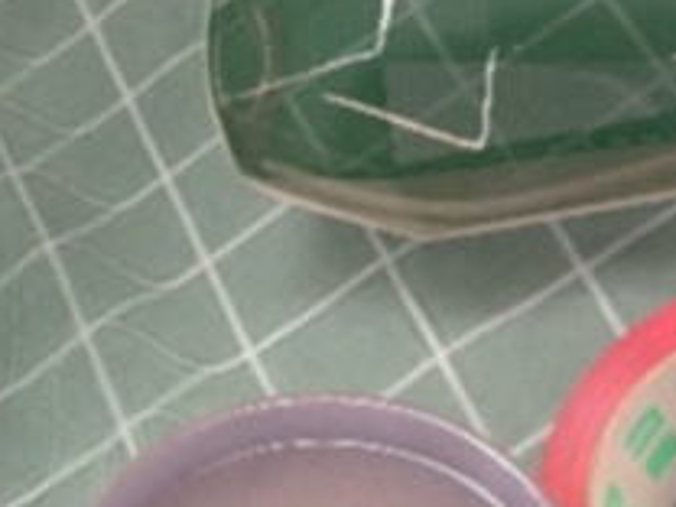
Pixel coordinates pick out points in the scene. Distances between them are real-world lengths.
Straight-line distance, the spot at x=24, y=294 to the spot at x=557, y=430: 23 centimeters.
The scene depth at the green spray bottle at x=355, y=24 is 47 centimeters.
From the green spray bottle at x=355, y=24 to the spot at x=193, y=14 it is 18 centimeters.
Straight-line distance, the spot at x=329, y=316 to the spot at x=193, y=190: 7 centimeters.
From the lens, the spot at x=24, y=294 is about 62 centimeters away.
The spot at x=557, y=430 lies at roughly 45 centimeters from the camera.
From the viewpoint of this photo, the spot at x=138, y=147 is 63 centimeters away.
